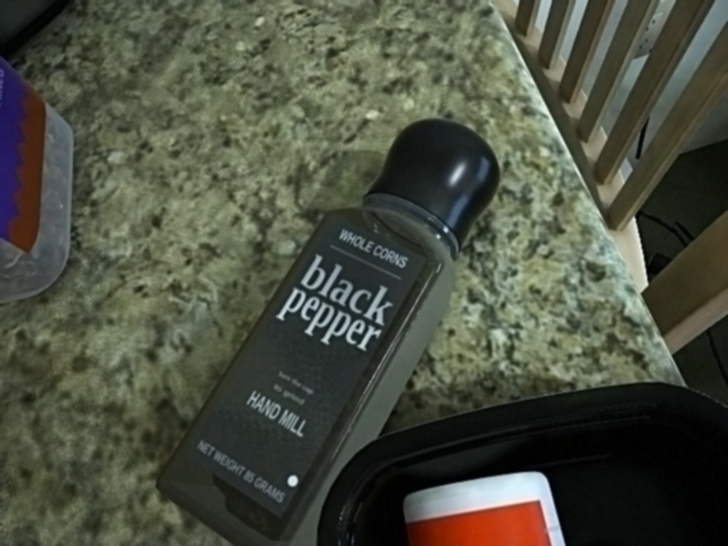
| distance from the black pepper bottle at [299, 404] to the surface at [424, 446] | 44 mm |
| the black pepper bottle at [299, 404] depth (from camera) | 202 mm |
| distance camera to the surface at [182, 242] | 297 mm |
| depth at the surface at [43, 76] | 357 mm |
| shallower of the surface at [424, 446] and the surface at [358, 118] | the surface at [424, 446] |
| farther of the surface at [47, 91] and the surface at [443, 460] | the surface at [47, 91] |
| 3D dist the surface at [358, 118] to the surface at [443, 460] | 178 mm |
